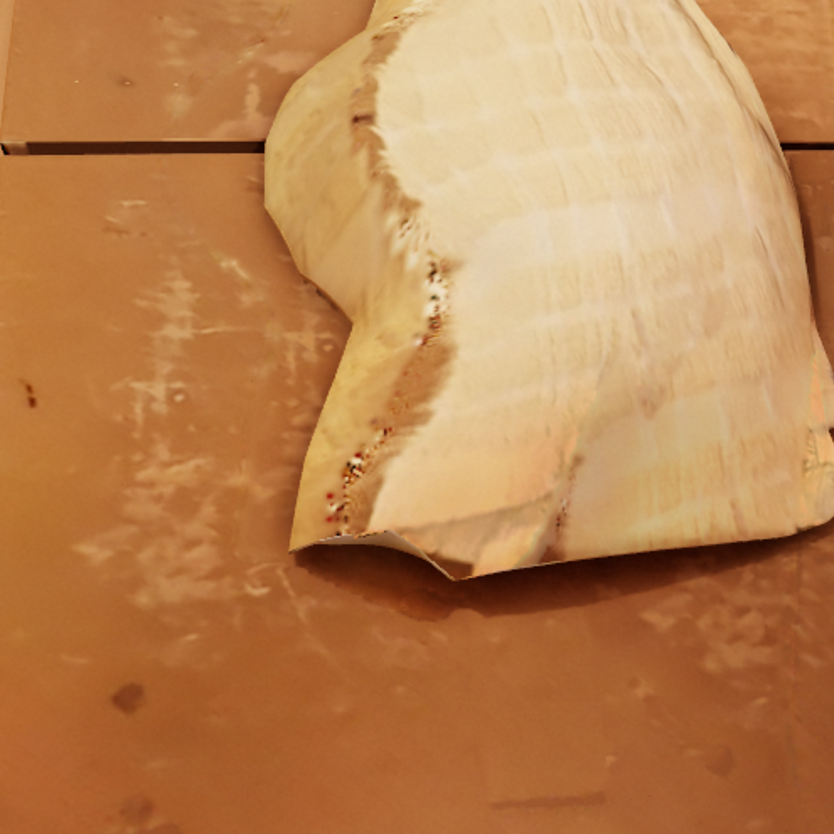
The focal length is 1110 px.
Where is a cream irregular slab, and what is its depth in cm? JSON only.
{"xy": [651, 317], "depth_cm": 29.1}
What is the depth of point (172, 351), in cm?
30.1
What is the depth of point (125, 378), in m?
0.296
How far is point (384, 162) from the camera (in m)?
0.280
